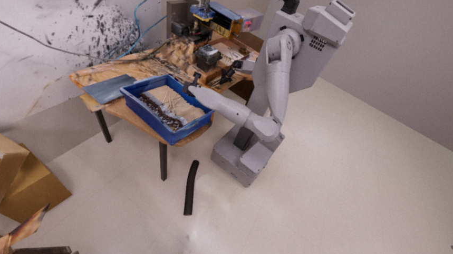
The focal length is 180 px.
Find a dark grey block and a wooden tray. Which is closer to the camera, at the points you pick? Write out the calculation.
Dark grey block: at (209, 54), depth ≈ 137.8 cm
Wooden tray: at (237, 43), depth ≈ 217.3 cm
Depths: 137.8 < 217.3
Answer: dark grey block
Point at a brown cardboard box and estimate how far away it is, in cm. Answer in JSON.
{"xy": [2, 189], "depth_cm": 95.9}
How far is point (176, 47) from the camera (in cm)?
149.2
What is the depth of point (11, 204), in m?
1.038
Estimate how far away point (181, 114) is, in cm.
111.4
